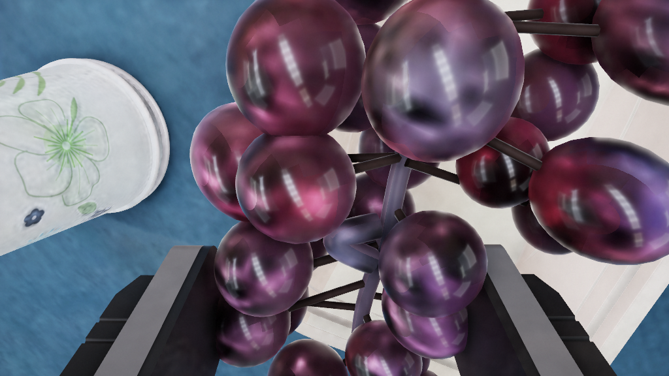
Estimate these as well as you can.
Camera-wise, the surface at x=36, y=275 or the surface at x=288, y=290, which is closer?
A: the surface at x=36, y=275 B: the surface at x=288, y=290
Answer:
B
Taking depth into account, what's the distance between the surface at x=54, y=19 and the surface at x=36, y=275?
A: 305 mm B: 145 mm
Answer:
B
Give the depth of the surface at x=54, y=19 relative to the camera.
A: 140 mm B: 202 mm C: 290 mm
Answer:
B
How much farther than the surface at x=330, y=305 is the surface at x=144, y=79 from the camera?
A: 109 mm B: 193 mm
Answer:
A
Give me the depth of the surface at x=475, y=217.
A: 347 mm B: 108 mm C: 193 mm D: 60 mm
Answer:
C
